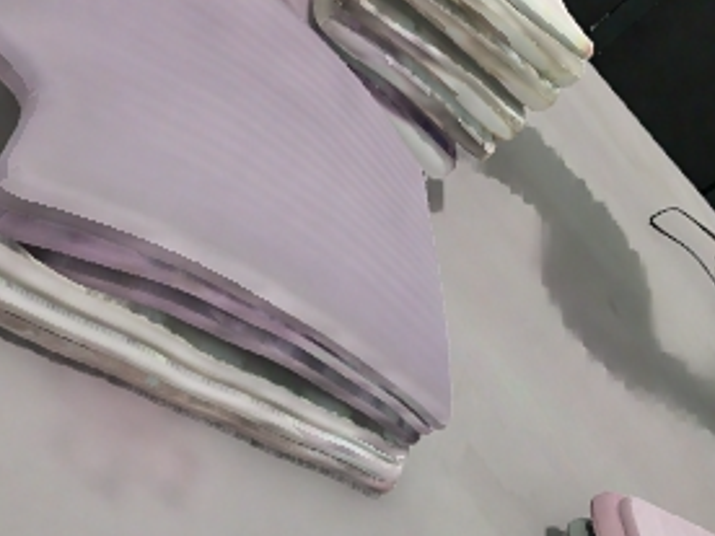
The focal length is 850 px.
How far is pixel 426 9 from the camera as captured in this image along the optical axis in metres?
0.37

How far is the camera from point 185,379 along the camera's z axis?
241mm

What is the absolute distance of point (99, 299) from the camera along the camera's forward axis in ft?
0.74

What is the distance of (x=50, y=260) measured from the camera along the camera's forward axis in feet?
0.72

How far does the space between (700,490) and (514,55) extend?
0.28 m

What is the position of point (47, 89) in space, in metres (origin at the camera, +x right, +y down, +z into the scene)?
(-0.079, -0.045, 0.224)

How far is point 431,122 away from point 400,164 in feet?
0.32

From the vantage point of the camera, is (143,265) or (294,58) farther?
(294,58)

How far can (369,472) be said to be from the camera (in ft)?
0.91

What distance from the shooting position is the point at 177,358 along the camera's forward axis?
0.24 m

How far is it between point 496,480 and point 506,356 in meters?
0.09

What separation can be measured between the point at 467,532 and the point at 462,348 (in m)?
0.10

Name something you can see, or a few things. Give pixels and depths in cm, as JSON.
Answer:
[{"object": "folded lilac cloth", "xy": [226, 223], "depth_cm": 22.8}]

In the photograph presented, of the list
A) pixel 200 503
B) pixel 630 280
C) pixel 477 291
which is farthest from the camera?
pixel 630 280

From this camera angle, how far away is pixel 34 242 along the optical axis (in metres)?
0.21

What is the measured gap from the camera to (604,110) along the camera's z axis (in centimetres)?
91.4

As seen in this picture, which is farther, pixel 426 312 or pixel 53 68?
pixel 426 312

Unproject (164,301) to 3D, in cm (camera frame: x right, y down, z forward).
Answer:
(-5.2, 0.9, 23.0)
